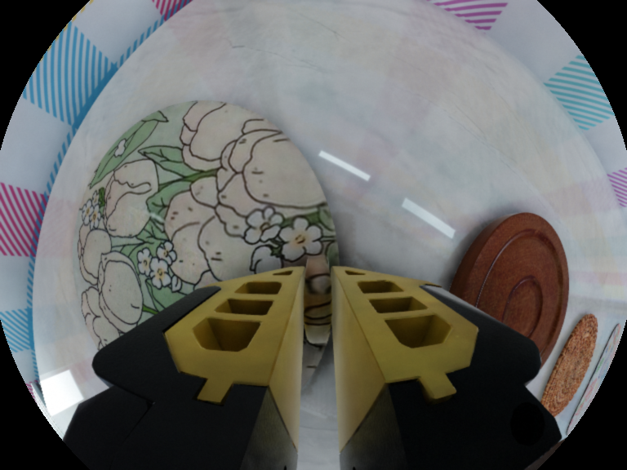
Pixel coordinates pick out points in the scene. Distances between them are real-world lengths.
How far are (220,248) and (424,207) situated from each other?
0.090 metres

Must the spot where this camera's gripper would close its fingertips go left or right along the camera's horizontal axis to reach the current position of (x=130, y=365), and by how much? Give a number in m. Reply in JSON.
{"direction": "left", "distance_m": 0.024}

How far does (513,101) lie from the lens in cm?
9.6

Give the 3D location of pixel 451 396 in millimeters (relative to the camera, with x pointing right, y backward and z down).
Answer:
(15, -16, 17)

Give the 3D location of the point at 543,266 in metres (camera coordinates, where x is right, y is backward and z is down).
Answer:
(0.131, -0.078, 0.018)

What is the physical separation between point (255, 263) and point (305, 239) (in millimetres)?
22

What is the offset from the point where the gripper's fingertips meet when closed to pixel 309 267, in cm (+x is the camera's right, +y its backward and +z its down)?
(-0.3, 0.6, -0.5)

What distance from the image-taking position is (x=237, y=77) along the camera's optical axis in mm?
100

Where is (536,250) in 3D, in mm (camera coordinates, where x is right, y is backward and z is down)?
(123, -79, 8)

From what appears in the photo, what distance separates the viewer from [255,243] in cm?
8.8

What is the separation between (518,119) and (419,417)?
0.185m

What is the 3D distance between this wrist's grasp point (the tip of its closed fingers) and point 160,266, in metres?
0.075

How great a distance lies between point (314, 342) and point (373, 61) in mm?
146

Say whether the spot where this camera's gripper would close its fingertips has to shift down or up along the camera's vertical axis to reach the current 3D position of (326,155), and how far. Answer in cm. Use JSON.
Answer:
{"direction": "up", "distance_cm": 5.2}

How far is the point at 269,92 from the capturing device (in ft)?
0.321

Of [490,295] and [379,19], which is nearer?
[490,295]

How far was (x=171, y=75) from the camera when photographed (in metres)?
0.102

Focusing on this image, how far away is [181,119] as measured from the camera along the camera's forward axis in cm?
9.5

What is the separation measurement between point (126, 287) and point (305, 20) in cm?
20.1

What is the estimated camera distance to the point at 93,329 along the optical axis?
0.284 ft

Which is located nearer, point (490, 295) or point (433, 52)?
point (490, 295)

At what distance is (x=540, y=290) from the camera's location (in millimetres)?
77

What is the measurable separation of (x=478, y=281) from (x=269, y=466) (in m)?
0.097

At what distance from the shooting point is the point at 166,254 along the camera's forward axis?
0.292ft
